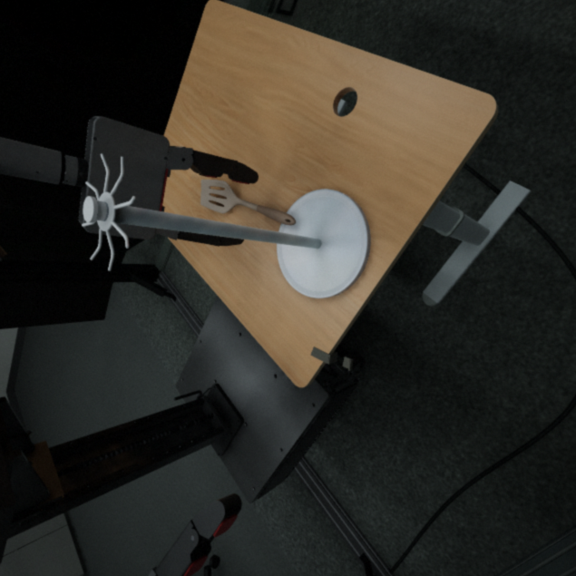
How far apart, point to point, are the beige slotted spatula near (x=278, y=217) and the white utensil stand near (x=312, y=252)? [m]
Answer:
0.103m
Given the spot at (x=445, y=546) and the beige slotted spatula near (x=278, y=217), return the one closer to the camera.
Answer:
the beige slotted spatula near (x=278, y=217)
Which lies at the greater depth: the spot at (x=219, y=435) or the white utensil stand near (x=312, y=252)?
Answer:
the spot at (x=219, y=435)
So how far is the spot at (x=219, y=435) from the spot at (x=319, y=358)? [m]
Answer:
0.591m
Camera-to-spot at (x=448, y=539) range? [m]
Answer:
1.113m
